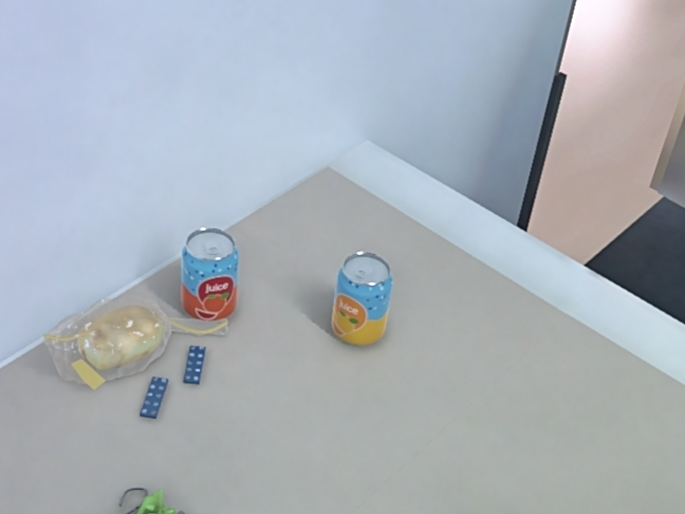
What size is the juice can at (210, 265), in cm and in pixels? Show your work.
Physical span ≈ 10.2 cm
Edges: (210, 228), (210, 320)
Span in pixels = 320 - 228 = 92 px
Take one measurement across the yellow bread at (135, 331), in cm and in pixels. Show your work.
Physical span ≈ 7.7 cm
Edges: (121, 298), (149, 363)
Span in pixels = √((149 - 121)² + (363 - 298)²) = 71 px
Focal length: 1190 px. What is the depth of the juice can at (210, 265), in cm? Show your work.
Depth = focal length × physical span / span in pixels = 1190 × 10.2 / 92 = 131.9 cm
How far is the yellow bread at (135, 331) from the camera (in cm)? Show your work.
Depth = focal length × physical span / span in pixels = 1190 × 7.7 / 71 = 129.1 cm
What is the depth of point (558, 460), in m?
1.27
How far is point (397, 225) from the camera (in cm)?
151.1
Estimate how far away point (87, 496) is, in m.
1.14
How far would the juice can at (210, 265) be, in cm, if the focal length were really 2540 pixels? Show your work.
Depth = focal length × physical span / span in pixels = 2540 × 10.2 / 92 = 281.6 cm
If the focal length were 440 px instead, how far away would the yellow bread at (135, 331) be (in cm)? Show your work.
Depth = focal length × physical span / span in pixels = 440 × 7.7 / 71 = 47.7 cm
